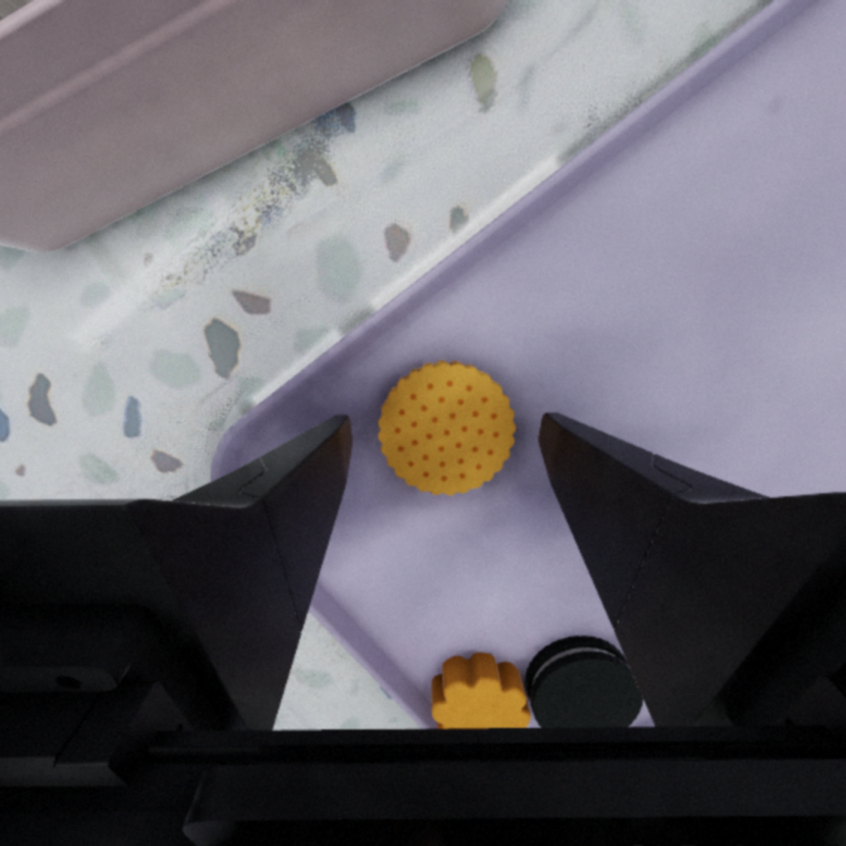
How far apart sideways are the gripper tips and pixel column 224, row 198, and in what direction? A rough figure will do. Reply in plain English. For pixel column 224, row 198: 0.07 m to the left.
Give the along-axis distance from the fingertip plane to pixel column 224, row 198. A rough figure will do. Reply in plain English. It's 0.04 m.
How far apart are the jaw tips and the round cookie seen at column 462, row 414? A rough figure will do. Reply in plain English. 0.01 m, roughly.
